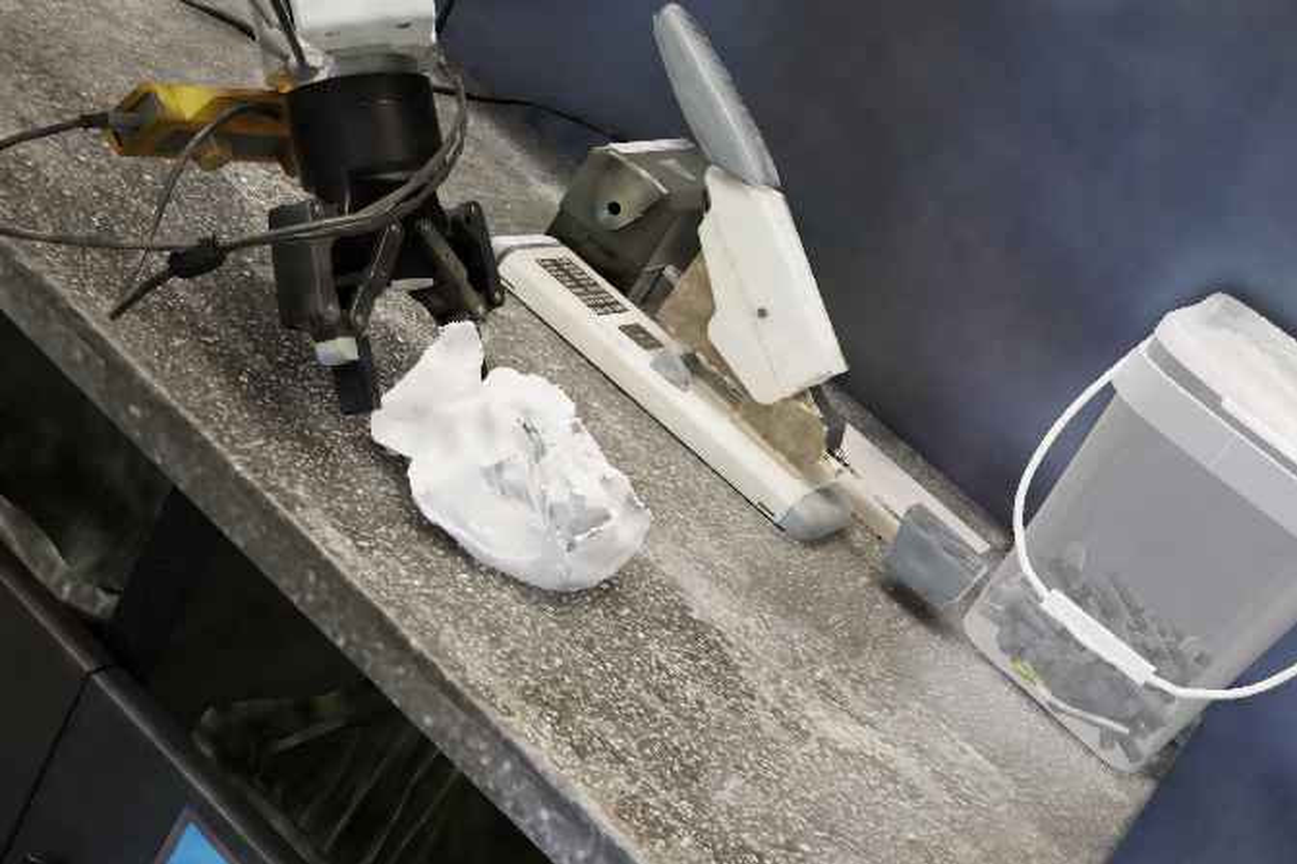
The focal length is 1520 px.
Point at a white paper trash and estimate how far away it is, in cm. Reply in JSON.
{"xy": [505, 528], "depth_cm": 76.9}
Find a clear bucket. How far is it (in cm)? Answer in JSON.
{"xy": [1093, 594], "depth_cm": 95.5}
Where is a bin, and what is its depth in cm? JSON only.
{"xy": [273, 754], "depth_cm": 92.2}
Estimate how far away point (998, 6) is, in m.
1.139
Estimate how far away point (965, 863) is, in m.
0.808
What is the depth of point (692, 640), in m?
0.832
